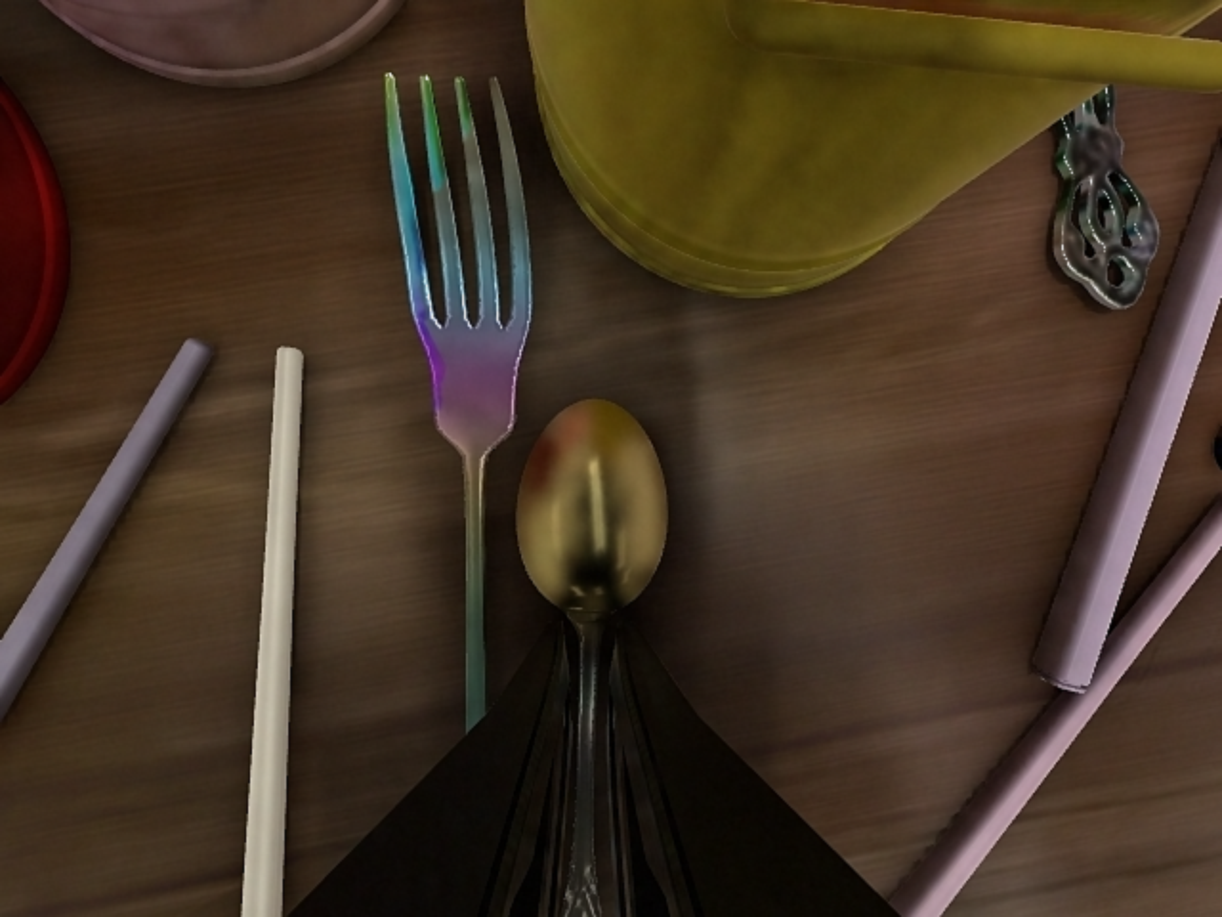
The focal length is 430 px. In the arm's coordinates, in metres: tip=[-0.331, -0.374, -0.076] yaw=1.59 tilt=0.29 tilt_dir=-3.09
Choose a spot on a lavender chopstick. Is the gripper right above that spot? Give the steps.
Lavender chopstick: pixel (1140, 419)
Where the gripper would land: (587, 640)
Error right in the image ≈ 0.119 m
Error up in the image ≈ 0.052 m
Image right, in the arm's axes = (cos(yaw), sin(yaw)) = (cos(1.59), sin(1.59)) = (-0.019, 1.000)
Image up, in the arm's axes = (-sin(yaw), cos(yaw)) = (-1.000, -0.019)
Move = error right × image right + error up × image up = 0.119 × (-0.019, 1.000) + 0.052 × (-1.000, -0.019) = (-0.054, 0.118) m
Goal = tip + move = (-0.331, -0.374) + (-0.054, 0.118) = (-0.385, -0.256) m
Length of the move = √((-0.054)² + 0.118²) = 0.130 m
Lined up (within 0.02 m)? 0.130 ≥ 0.02, so no
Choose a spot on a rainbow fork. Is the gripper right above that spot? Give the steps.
Rainbow fork: pixel (495, 360)
Where the gripper would land: (587, 640)
Error right in the image ≈ -0.020 m
Error up in the image ≈ 0.060 m
Image right, in the arm's axes = (cos(yaw), sin(yaw)) = (cos(1.59), sin(1.59)) = (-0.019, 1.000)
Image up, in the arm's axes = (-sin(yaw), cos(yaw)) = (-1.000, -0.019)
Move = error right × image right + error up × image up = -0.020 × (-0.019, 1.000) + 0.060 × (-1.000, -0.019) = (-0.060, -0.021) m
Goal = tip + move = (-0.331, -0.374) + (-0.060, -0.021) = (-0.391, -0.395) m
Length of the move = √((-0.060)² + (-0.021)²) = 0.064 m
Lined up (within 0.02 m)? 0.064 ≥ 0.02, so no
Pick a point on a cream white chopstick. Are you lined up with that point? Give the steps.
Cream white chopstick: pixel (287, 404)
Where the gripper would land: (587, 640)
Error right in the image ≈ -0.060 m
Error up in the image ≈ 0.051 m
Image right, in the arm's axes = (cos(yaw), sin(yaw)) = (cos(1.59), sin(1.59)) = (-0.019, 1.000)
Image up, in the arm's axes = (-sin(yaw), cos(yaw)) = (-1.000, -0.019)
Move = error right × image right + error up × image up = -0.060 × (-0.019, 1.000) + 0.051 × (-1.000, -0.019) = (-0.050, -0.061) m
Goal = tip + move = (-0.331, -0.374) + (-0.050, -0.061) = (-0.381, -0.435) m
Length of the move = √((-0.050)² + (-0.061)²) = 0.079 m
Lined up (within 0.02 m)? 0.079 ≥ 0.02, so no
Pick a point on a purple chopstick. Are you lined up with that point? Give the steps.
Purple chopstick: pixel (172, 398)
Where the gripper would land: (587, 640)
Error right in the image ≈ -0.082 m
Error up in the image ≈ 0.052 m
Image right, in the arm's axes = (cos(yaw), sin(yaw)) = (cos(1.59), sin(1.59)) = (-0.019, 1.000)
Image up, in the arm's axes = (-sin(yaw), cos(yaw)) = (-1.000, -0.019)
Move = error right × image right + error up × image up = -0.082 × (-0.019, 1.000) + 0.052 × (-1.000, -0.019) = (-0.050, -0.083) m
Goal = tip + move = (-0.331, -0.374) + (-0.050, -0.083) = (-0.381, -0.457) m
Length of the move = √((-0.050)² + (-0.083)²) = 0.097 m
Lined up (within 0.02 m)? 0.097 ≥ 0.02, so no
